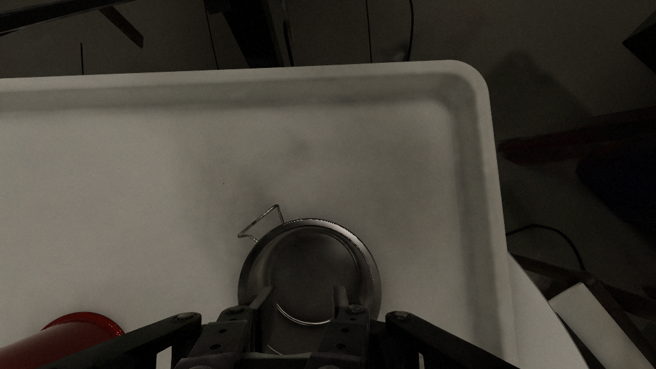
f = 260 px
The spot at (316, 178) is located 11 centimeters from the end effector's fingertips.
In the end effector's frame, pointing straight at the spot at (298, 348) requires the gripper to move down.
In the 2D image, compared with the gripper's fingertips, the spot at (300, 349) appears lower.
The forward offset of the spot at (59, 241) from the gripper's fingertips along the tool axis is 8 centimeters.
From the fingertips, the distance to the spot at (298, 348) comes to 6 centimeters.
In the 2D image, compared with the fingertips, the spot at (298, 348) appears lower.
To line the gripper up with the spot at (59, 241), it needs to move 22 centimeters to the left.
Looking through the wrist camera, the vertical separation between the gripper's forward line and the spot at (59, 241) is 3 centimeters up.
